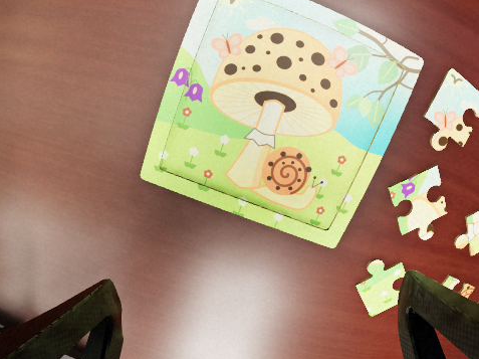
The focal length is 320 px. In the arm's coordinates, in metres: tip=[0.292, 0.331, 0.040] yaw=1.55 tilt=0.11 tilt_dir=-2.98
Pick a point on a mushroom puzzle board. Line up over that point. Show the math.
Mushroom puzzle board: at (257, 100)
Where the gripper would land: (258, 180)
Gap right in the image ≈ 0.001 m
Gap up in the image ≈ 0.052 m
Image right, in the arm's axes = (cos(yaw), sin(yaw)) = (cos(1.55), sin(1.55)) = (0.021, 1.000)
Image up, in the arm's axes = (-sin(yaw), cos(yaw)) = (-1.000, 0.021)
Move = gap right × image right + gap up × image up = 0.001 × (0.021, 1.000) + 0.052 × (-1.000, 0.021) = (-0.052, 0.002) m
Goal = tip + move = (0.292, 0.331) + (-0.052, 0.002) = (0.240, 0.333) m
Distance to move = √((-0.052)² + 0.002²) = 0.052 m
Lined up before moving (within 0.02 m)? 0.052 ≥ 0.02, so no
